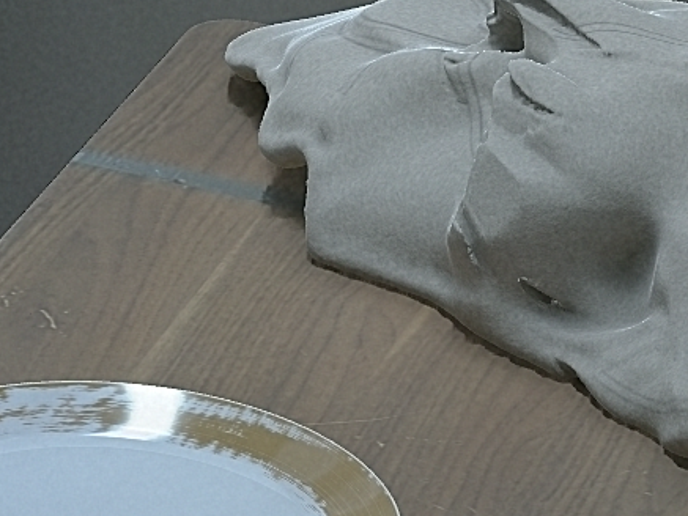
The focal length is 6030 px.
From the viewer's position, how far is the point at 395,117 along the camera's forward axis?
303.0 cm

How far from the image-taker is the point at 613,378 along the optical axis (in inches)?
114.23

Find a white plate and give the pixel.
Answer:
[232,494]

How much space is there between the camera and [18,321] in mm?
2944

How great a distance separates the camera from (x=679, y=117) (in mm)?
2944

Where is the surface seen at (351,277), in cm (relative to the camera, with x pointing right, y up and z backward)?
(0.4, -1.0, -302.3)

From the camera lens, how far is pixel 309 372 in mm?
2920

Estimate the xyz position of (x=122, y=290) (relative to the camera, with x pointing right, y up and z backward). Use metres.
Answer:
(-0.110, -0.016, -2.987)

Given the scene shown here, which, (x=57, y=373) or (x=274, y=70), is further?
(x=274, y=70)

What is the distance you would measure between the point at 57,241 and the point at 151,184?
3.56 inches

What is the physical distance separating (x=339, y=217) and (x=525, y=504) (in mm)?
266

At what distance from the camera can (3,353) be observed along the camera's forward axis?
9.551 ft

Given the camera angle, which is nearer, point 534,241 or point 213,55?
point 534,241

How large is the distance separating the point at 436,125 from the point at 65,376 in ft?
0.840

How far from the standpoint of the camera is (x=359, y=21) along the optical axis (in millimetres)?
3111

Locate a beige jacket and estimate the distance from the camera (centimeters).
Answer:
[668,143], 293.8 centimeters

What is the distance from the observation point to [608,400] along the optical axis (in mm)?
2899

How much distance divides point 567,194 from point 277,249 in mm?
190
